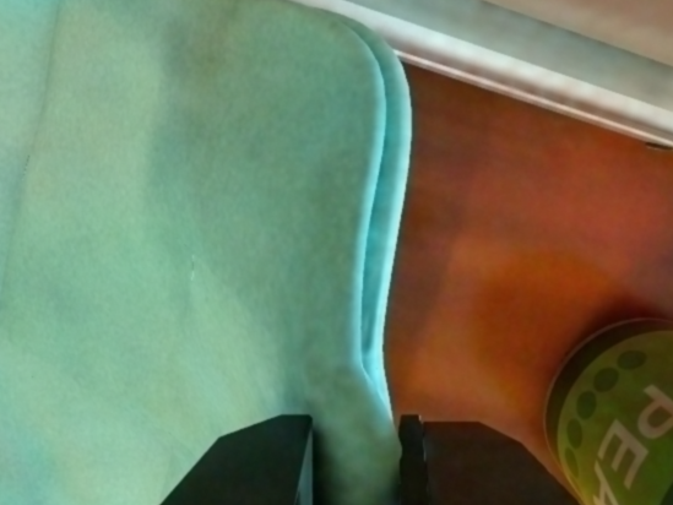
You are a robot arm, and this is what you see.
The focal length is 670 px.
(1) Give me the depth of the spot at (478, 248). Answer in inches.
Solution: 5.6 inches.
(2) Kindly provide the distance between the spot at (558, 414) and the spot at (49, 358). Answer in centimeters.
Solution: 10.2 centimeters.
